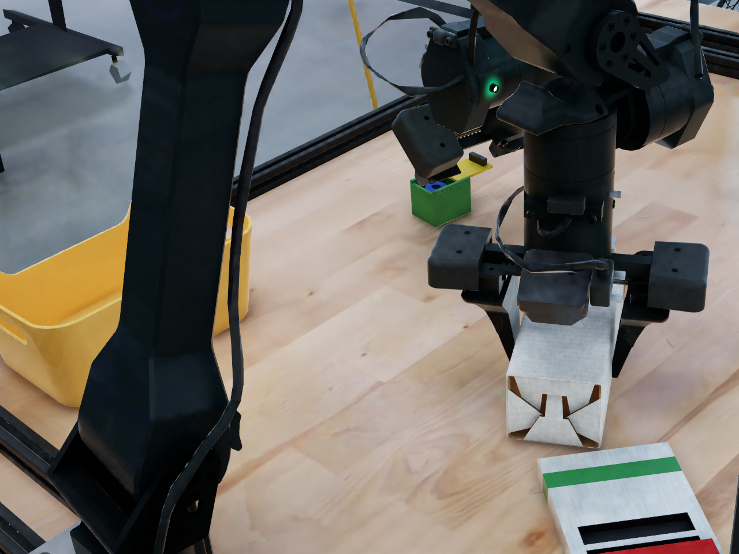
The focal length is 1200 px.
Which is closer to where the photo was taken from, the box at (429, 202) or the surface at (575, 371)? Between the box at (429, 202) and the surface at (575, 371), the one that comes first in depth is the surface at (575, 371).
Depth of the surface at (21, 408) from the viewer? The surface at (21, 408) lies at roughly 882 mm from the camera.
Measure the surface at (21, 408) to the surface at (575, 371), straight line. Going straight from the surface at (21, 408) to the surface at (575, 371) covers 406 mm.
